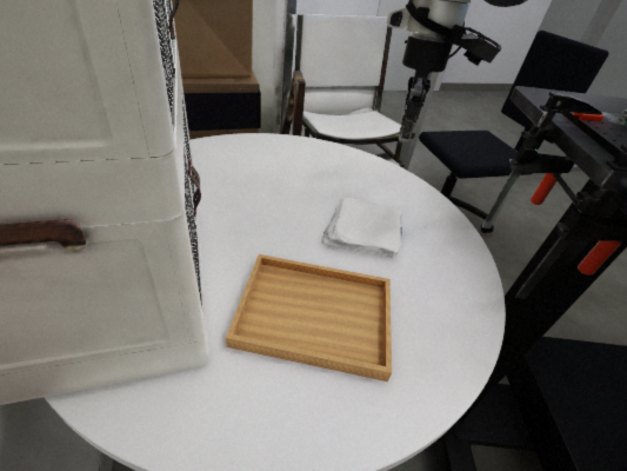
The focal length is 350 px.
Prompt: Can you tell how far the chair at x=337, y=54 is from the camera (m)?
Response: 1.603 m.

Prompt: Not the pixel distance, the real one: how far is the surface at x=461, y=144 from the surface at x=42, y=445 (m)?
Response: 1.957 m.

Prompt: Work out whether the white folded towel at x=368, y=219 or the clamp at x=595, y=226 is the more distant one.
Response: The white folded towel.

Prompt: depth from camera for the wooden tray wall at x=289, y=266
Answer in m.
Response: 0.639 m.

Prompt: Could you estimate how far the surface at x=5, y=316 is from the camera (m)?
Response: 0.339 m.

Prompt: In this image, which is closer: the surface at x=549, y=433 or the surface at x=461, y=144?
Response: The surface at x=549, y=433.

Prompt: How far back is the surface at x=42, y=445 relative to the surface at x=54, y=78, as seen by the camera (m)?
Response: 0.431 m.

